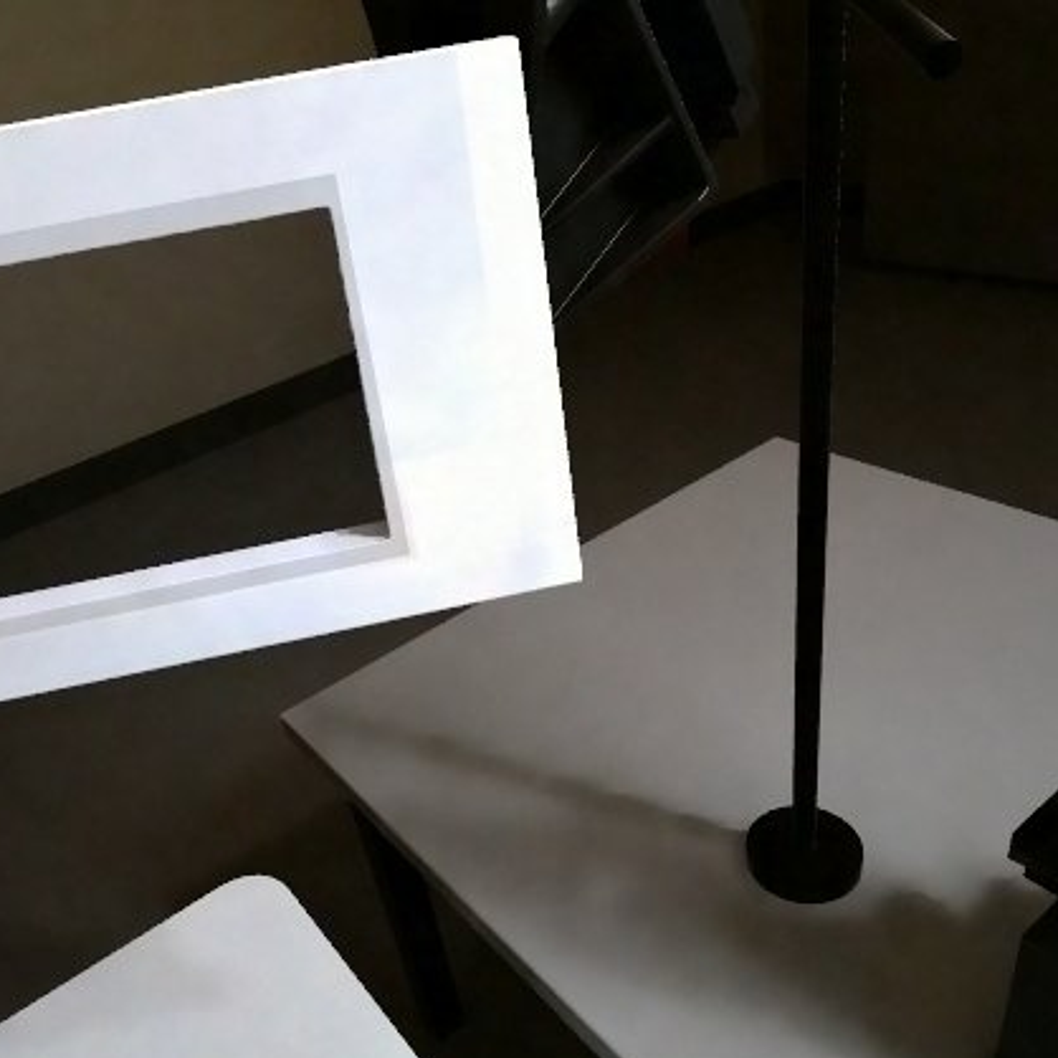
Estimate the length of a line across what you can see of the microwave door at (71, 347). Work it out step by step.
Physical size: about 12.3 cm
Edges: (31, 119), (129, 672)
Apparent size = sqrt((129 - 31)^2 + (672 - 119)^2) = 562 px
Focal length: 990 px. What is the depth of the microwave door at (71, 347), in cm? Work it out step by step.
Depth = focal length * physical size / apparent size = 990 * 12.3 / 562 = 21.7 cm
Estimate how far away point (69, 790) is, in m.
1.501
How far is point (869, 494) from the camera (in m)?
0.967
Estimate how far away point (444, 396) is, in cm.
22.3
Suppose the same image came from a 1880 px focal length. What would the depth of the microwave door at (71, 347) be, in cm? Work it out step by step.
Depth = focal length * physical size / apparent size = 1880 * 12.3 / 562 = 41.1 cm
